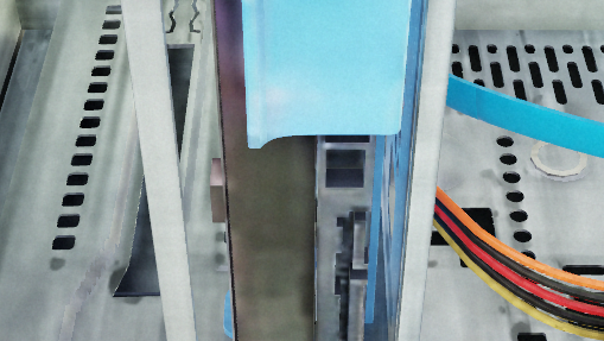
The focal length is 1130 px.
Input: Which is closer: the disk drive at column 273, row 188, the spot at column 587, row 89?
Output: disk drive at column 273, row 188
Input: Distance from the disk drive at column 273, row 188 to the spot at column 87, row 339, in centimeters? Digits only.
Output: 7.5
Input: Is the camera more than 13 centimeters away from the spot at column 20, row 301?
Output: Yes
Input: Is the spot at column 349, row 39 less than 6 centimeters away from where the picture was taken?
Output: No
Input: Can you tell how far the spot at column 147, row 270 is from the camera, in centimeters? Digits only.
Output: 24.6
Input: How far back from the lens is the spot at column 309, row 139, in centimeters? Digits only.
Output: 16.0
